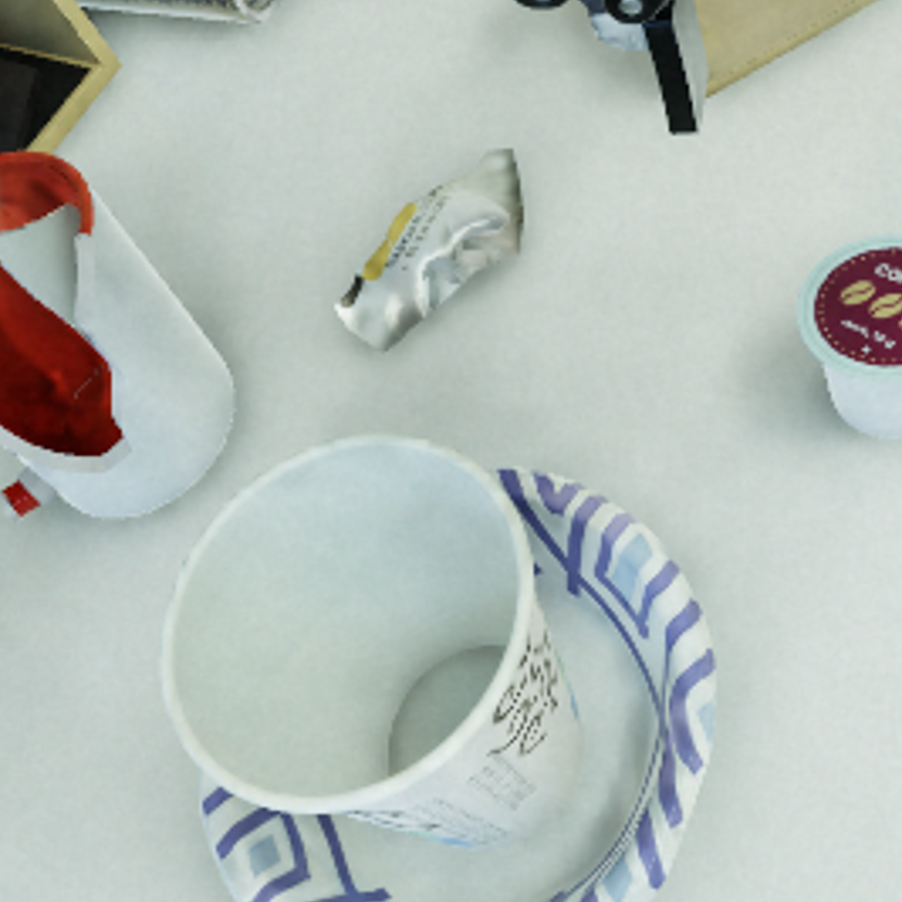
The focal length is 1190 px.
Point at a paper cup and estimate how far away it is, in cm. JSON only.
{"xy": [315, 619], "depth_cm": 32.0}
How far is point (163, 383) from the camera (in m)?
0.403
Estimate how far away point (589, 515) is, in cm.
34.2
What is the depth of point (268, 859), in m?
0.323
